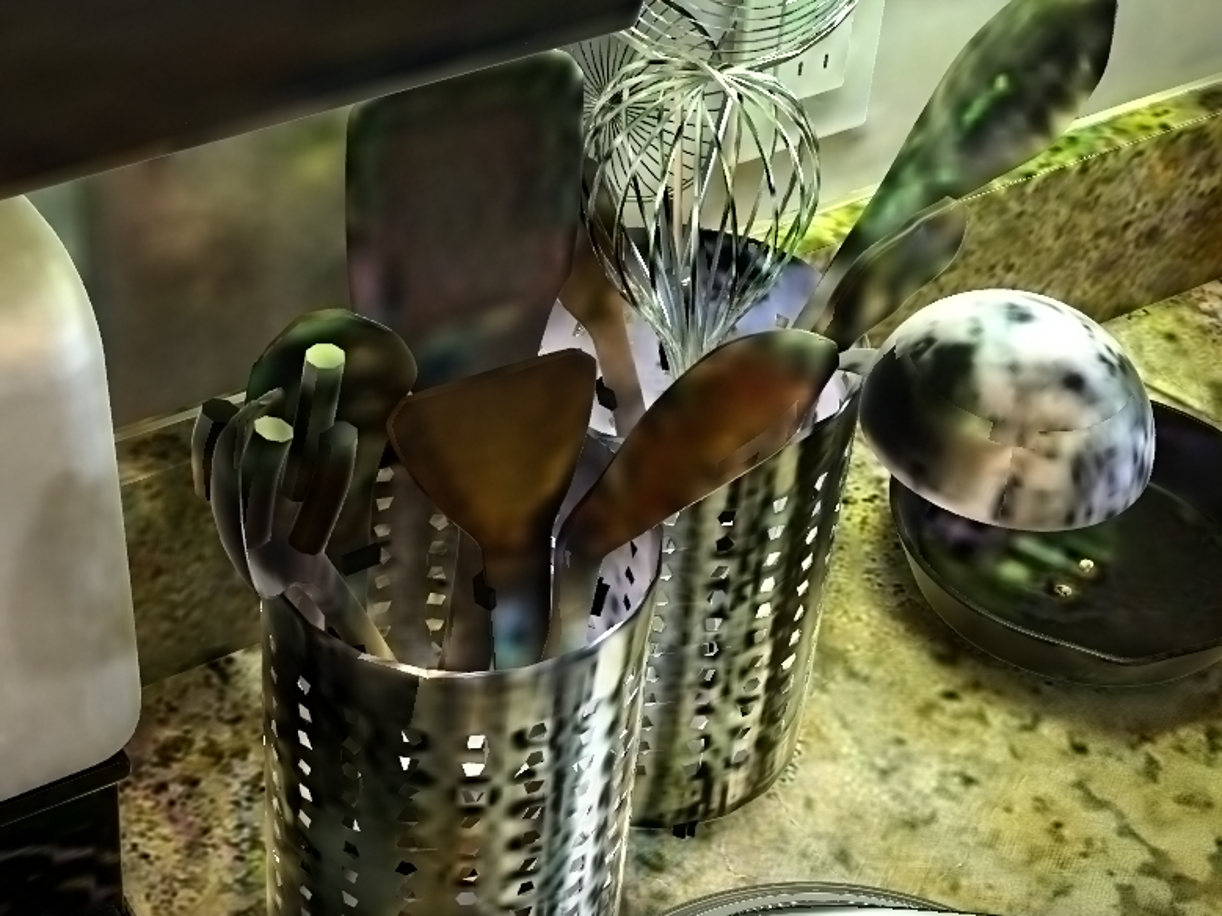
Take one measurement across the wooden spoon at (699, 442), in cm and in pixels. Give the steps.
Real size ≈ 10.9 cm
Edges: (552, 591), (810, 332)
Size in pixels = √((810 - 552)² + (591 - 332)²) = 366 px
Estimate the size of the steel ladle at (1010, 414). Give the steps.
Real size ≈ 7.8 cm
Edges: (882, 464), (1135, 367)
Size in pixels = √((1135 - 882)² + (464 - 367)²) = 271 px
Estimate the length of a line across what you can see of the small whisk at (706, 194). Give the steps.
Real size ≈ 8.3 cm
Edges: (626, 66), (767, 291)
Size in pixels = √((767 - 626)² + (291 - 66)²) = 266 px
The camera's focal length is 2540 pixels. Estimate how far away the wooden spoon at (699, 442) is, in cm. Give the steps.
Depth = focal length · real size / size in pixels = 2540 · 10.9 / 366 = 75.6 cm
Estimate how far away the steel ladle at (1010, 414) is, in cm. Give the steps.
Depth = focal length · real size / size in pixels = 2540 · 7.8 / 271 = 73.1 cm
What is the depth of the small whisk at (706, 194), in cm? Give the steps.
Depth = focal length · real size / size in pixels = 2540 · 8.3 / 266 = 79.3 cm
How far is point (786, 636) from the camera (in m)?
0.857
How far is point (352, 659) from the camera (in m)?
0.714
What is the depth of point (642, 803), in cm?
89.0
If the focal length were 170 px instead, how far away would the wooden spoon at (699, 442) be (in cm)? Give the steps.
Depth = focal length · real size / size in pixels = 170 · 10.9 / 366 = 5.1 cm
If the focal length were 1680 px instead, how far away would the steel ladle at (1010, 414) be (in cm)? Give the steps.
Depth = focal length · real size / size in pixels = 1680 · 7.8 / 271 = 48.4 cm
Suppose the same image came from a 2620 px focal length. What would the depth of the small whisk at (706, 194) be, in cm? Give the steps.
Depth = focal length · real size / size in pixels = 2620 · 8.3 / 266 = 81.8 cm
